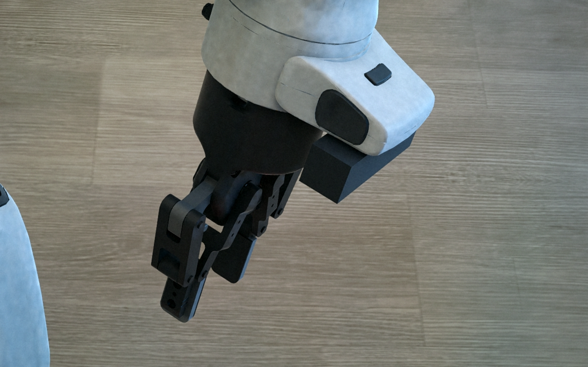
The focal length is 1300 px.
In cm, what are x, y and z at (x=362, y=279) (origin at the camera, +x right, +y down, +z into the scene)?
(6.3, 8.8, 119.1)

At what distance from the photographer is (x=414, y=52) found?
4.595 ft

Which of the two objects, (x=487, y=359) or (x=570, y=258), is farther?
(x=570, y=258)

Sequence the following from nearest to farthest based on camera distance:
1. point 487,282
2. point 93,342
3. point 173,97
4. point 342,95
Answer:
point 342,95 → point 93,342 → point 487,282 → point 173,97

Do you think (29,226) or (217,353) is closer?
(217,353)

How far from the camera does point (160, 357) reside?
3.671ft

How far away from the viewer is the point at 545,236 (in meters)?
1.242

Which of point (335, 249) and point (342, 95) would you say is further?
point (335, 249)

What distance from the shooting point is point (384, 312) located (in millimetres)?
1168

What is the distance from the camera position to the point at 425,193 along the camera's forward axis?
4.155ft

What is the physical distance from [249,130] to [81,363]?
0.461 m

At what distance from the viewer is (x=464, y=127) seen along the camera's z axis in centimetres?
133.1

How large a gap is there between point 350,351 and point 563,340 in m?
0.194

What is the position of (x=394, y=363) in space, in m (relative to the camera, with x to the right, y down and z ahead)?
(0.088, 0.157, 1.133)

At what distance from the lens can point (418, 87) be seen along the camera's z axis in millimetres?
717

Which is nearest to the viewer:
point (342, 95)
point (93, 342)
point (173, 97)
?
point (342, 95)

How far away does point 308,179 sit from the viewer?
696 millimetres

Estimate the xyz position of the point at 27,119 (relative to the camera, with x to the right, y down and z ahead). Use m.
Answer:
(-0.265, -0.063, 1.292)

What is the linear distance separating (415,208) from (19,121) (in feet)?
1.316

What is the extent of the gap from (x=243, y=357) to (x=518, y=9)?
56.7 centimetres

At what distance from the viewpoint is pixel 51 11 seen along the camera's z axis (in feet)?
4.593

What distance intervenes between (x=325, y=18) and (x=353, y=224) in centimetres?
57.6

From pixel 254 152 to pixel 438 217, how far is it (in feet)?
1.805
